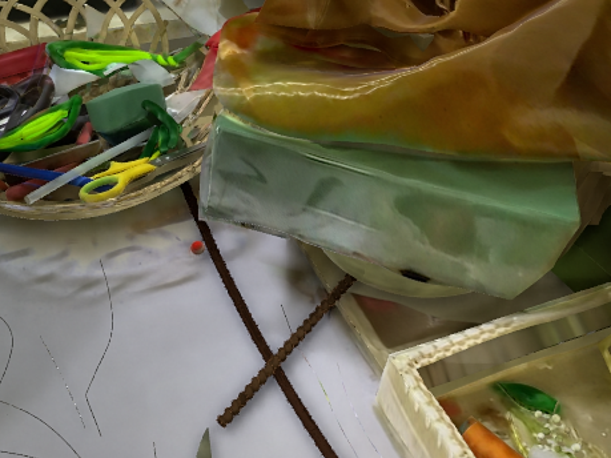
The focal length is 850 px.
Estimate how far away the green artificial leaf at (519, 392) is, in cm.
57.1
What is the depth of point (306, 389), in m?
0.613
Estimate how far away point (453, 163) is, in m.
0.538
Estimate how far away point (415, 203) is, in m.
0.545
